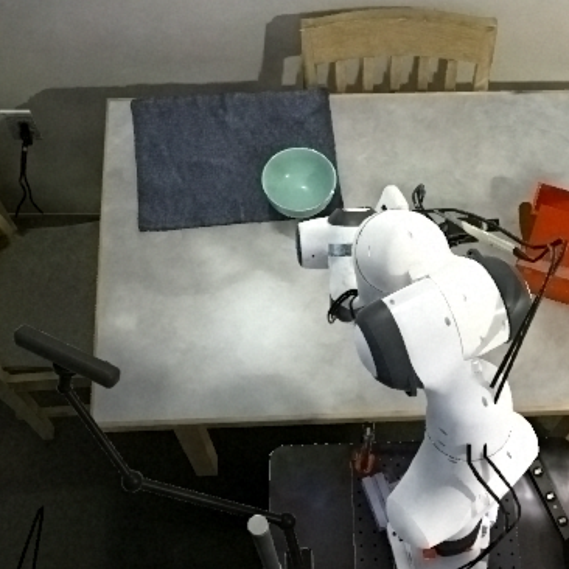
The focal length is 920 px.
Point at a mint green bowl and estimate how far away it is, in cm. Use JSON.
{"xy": [299, 181], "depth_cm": 194.2}
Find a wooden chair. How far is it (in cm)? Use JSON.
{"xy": [16, 279], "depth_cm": 218.5}
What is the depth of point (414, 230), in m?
1.106
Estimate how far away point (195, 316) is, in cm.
183.3
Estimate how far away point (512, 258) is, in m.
1.908
